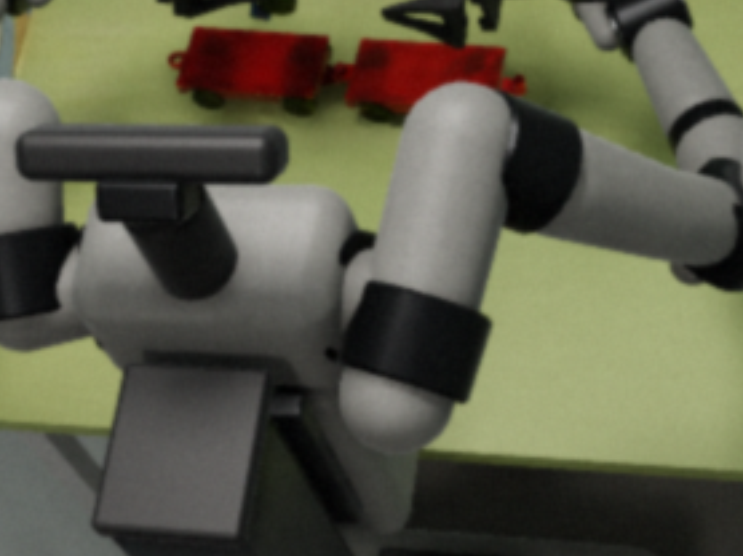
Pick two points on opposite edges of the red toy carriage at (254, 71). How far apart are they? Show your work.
Physical size ~ 18.0 cm
Endpoints: (168, 65), (333, 77)
Apparent size = sqrt((333 - 168)**2 + (77 - 65)**2) = 165 px
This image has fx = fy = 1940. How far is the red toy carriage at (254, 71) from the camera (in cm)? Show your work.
Distance = focal length * physical size / apparent size = 1940 * 18.0 / 165 = 211.6 cm
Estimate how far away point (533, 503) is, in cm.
255.3
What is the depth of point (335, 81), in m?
2.002
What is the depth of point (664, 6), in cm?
164.8
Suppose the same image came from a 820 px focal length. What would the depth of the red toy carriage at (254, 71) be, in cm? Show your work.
Distance = focal length * physical size / apparent size = 820 * 18.0 / 165 = 89.5 cm
